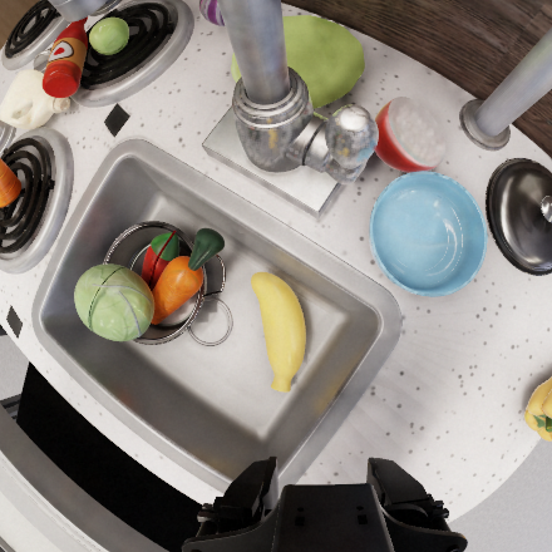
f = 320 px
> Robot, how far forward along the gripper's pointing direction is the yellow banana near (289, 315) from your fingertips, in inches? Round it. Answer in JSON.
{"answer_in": 4}
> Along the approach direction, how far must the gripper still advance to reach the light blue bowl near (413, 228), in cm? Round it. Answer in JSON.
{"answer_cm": 6}
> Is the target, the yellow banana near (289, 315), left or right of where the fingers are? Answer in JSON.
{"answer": "left"}
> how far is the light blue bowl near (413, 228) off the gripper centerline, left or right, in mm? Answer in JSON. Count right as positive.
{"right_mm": 61}
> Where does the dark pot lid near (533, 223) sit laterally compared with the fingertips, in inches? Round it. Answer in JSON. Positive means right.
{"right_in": 6}
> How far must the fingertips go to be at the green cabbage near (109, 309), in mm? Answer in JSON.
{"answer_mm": 174}
